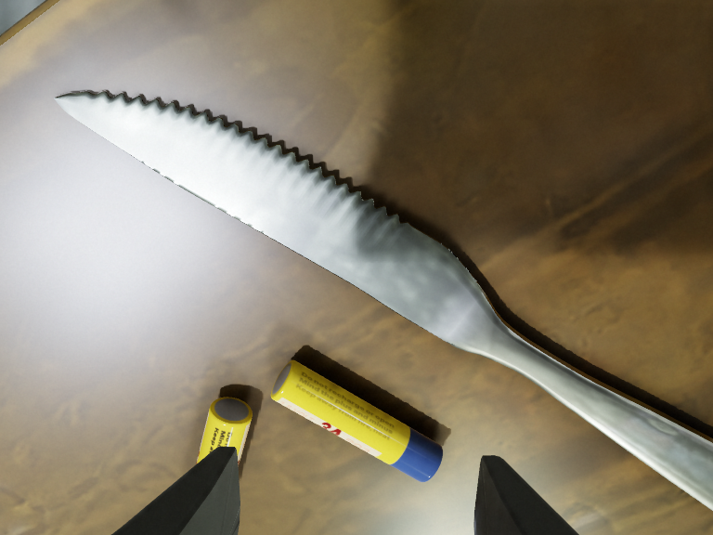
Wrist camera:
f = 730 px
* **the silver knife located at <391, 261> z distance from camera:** 6.2 inches
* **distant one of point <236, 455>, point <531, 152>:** point <531, 152>
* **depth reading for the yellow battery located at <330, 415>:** 6.6 inches
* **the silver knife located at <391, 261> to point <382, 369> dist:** 1.2 inches
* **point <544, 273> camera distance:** 6.4 inches
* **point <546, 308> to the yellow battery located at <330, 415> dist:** 2.2 inches
